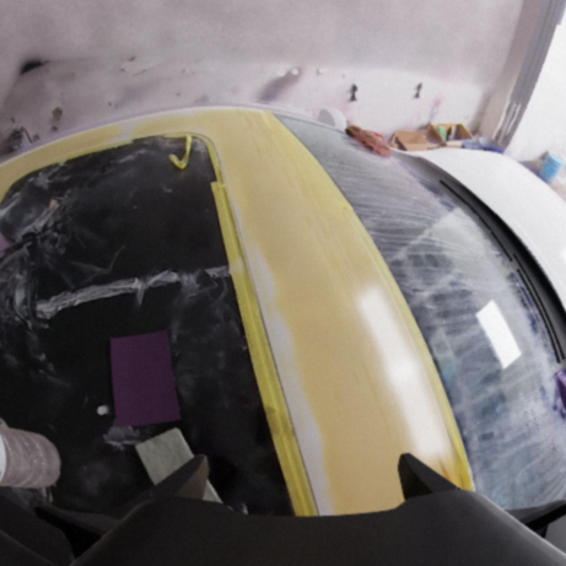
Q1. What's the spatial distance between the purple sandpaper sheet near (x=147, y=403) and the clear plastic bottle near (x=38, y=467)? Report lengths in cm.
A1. 14.8 cm

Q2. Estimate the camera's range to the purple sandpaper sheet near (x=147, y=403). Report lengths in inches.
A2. 12.0 in

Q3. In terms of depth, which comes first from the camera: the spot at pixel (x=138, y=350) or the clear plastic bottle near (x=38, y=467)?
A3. the clear plastic bottle near (x=38, y=467)

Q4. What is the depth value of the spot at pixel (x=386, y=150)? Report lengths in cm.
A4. 95.5 cm

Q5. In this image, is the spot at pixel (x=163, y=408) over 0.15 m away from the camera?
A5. yep

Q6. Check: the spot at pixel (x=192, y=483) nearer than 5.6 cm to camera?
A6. nope

